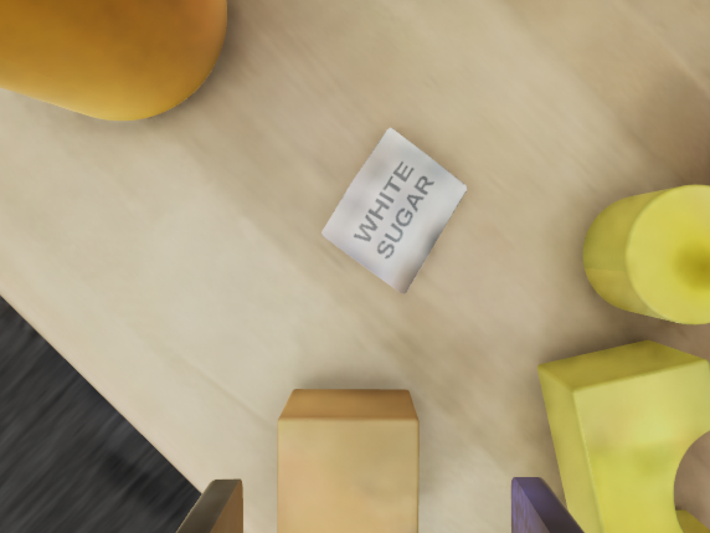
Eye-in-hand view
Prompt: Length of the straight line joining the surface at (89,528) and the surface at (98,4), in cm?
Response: 128.8 cm

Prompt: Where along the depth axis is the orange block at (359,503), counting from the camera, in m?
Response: 0.164 m

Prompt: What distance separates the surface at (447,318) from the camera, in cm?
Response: 19.8 cm

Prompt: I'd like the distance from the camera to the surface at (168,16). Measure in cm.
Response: 14.4 cm

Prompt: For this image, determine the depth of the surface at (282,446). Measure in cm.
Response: 16.4 cm

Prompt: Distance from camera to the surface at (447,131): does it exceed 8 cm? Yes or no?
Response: yes

